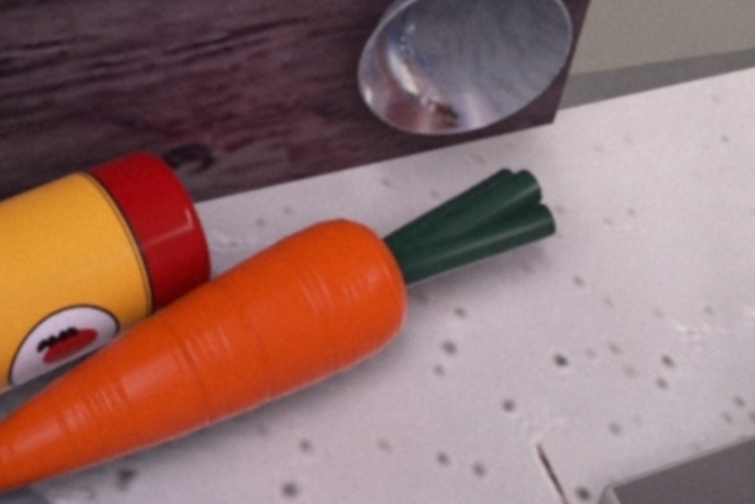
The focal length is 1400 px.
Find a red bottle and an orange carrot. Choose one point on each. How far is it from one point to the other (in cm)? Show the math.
Red bottle: at (51, 289), depth ≈ 26.2 cm
Orange carrot: at (223, 330), depth ≈ 26.7 cm
Difference across the image ≈ 3.2 cm
Depth difference = 26.7 − 26.2 = 0.5 cm
Total distance = √(difference across the image² + depth difference²) = √(3.2² + 0.5²) = 3.2 cm
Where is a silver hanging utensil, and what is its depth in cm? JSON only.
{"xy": [420, 46], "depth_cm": 31.2}
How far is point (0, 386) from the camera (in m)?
0.26
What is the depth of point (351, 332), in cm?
27.8
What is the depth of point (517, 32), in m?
0.31
